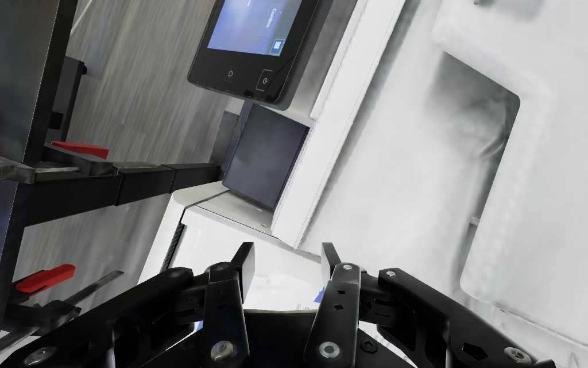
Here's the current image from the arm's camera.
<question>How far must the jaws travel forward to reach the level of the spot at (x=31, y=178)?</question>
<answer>5.9 centimetres from the fingertips.</answer>
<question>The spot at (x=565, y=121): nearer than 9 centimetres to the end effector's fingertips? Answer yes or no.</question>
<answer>No</answer>
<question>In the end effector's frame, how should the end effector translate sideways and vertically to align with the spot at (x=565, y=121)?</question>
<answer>The in-plane displacement from the gripper axis to the spot at (x=565, y=121) amounts to 18.7 centimetres to the right and 9.0 centimetres up.</answer>
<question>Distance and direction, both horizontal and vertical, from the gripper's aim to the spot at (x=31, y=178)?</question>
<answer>23.0 centimetres to the left and 4.8 centimetres up to line up with the spot at (x=31, y=178).</answer>
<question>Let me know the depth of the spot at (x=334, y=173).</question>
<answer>It's 25.3 centimetres away.</answer>
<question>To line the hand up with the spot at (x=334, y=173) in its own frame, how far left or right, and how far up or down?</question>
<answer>Aligning the claw with the spot at (x=334, y=173) in the tool frame takes 4.7 centimetres to the right and 5.0 centimetres up.</answer>
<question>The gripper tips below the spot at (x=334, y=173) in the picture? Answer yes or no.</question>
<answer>Yes.</answer>
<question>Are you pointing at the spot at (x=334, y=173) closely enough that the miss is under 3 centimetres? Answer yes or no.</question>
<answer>No</answer>
